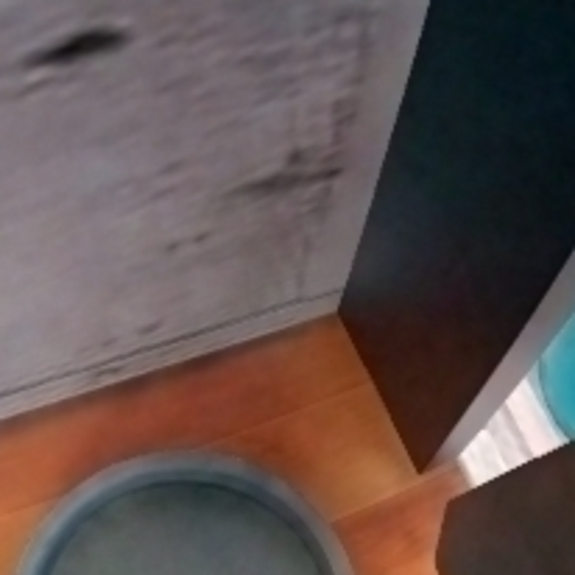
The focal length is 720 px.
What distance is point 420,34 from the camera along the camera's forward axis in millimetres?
114

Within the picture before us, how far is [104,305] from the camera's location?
143 mm

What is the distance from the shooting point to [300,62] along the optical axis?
0.109 metres

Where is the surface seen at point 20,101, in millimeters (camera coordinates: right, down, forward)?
(-35, -26, 91)

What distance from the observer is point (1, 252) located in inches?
4.53

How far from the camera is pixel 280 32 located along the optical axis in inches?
3.99

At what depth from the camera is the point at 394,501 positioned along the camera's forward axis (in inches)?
6.66

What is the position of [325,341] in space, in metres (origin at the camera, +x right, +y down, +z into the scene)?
(0.010, 0.014, 0.189)

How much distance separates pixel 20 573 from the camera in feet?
0.389

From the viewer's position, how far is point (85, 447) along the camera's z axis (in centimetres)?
16.6

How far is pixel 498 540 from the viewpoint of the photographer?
83mm

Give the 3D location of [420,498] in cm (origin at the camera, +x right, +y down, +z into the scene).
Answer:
(3.4, 5.1, 17.0)
